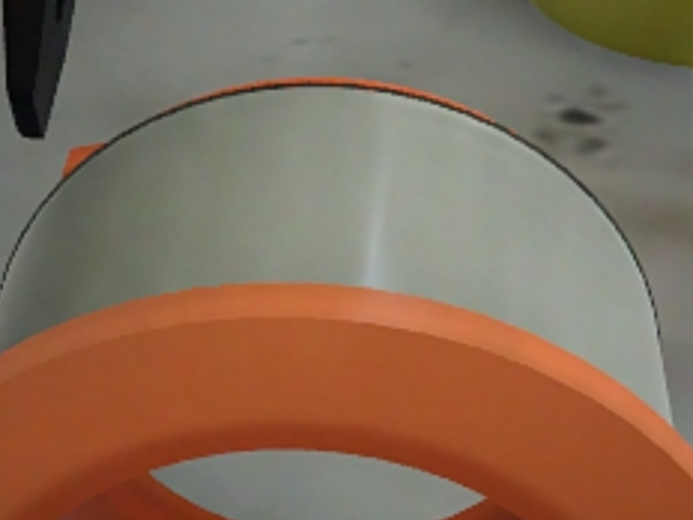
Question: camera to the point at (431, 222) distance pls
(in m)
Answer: 0.177 metres

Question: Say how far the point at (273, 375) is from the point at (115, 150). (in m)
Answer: 0.055 metres

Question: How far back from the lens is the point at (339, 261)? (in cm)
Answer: 16.9 centimetres

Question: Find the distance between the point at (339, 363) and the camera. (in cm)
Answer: 15.2 centimetres

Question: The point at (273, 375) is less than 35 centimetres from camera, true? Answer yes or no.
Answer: yes

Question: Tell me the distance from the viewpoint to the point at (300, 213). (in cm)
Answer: 17.6 centimetres

